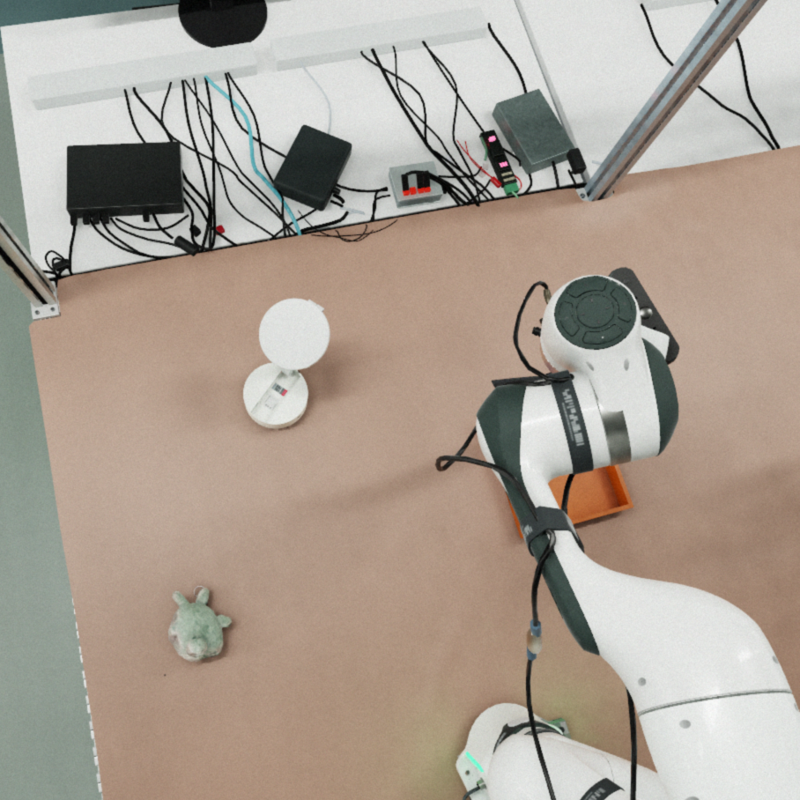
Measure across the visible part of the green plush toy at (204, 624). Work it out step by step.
Actual span ≈ 9.3 cm
Edge pixels: (170, 621), (226, 627)
Apparent span = √((226 − 170)² + (627 − 621)²) = 56 px
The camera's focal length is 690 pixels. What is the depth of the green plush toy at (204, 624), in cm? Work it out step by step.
Distance from the camera = focal length × actual span / apparent span = 690 × 9.3 / 56 = 114.6 cm
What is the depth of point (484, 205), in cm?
148.2
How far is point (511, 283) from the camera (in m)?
1.434
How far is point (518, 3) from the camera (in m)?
1.674
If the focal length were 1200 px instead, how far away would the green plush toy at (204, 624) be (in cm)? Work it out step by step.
Distance from the camera = focal length × actual span / apparent span = 1200 × 9.3 / 56 = 199.3 cm
